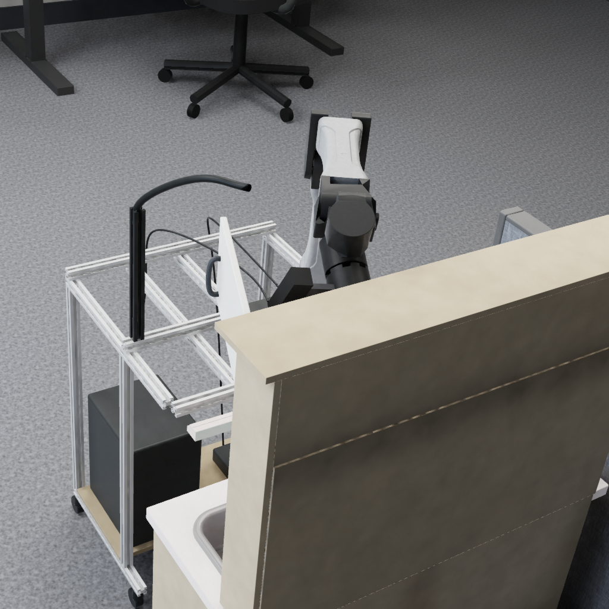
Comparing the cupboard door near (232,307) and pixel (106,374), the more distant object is pixel (106,374).
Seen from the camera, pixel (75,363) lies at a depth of 2.18 metres.
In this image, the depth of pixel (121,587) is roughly 2.25 metres.
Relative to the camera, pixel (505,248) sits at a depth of 1.41 metres.
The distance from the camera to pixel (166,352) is 2.94 metres.
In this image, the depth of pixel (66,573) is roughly 2.27 metres.
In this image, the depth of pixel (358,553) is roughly 1.40 metres.
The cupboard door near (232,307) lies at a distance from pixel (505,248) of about 0.36 metres.
